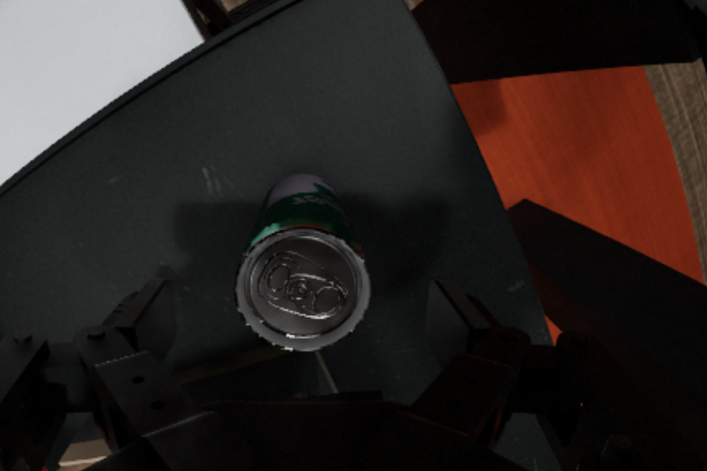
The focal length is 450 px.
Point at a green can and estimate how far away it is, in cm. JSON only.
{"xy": [301, 259], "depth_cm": 16.5}
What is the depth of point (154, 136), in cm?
28.4
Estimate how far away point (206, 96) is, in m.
0.28
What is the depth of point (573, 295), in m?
0.60
